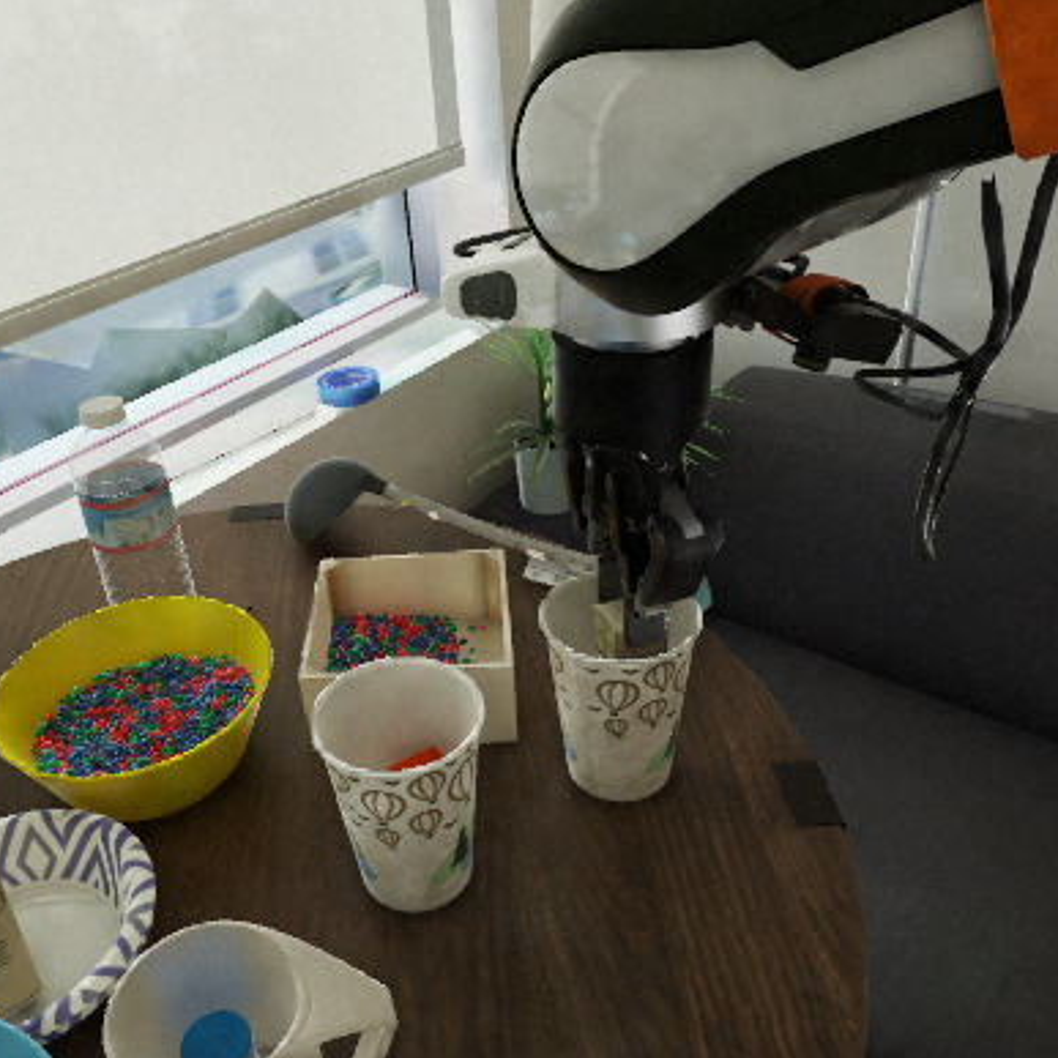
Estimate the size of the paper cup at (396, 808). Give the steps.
Real span ≈ 13.3 cm
Edge pixels: (396, 656), (396, 909)
Span in pixels = 909 - 656 = 253 px
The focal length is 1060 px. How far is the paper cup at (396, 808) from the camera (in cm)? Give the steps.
Distance from the camera = focal length × real span / span in pixels = 1060 × 13.3 / 253 = 55.7 cm
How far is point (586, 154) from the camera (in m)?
0.310
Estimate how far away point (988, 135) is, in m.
0.245
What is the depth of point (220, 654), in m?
0.719
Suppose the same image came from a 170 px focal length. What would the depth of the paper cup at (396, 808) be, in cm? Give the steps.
Distance from the camera = focal length × real span / span in pixels = 170 × 13.3 / 253 = 8.9 cm
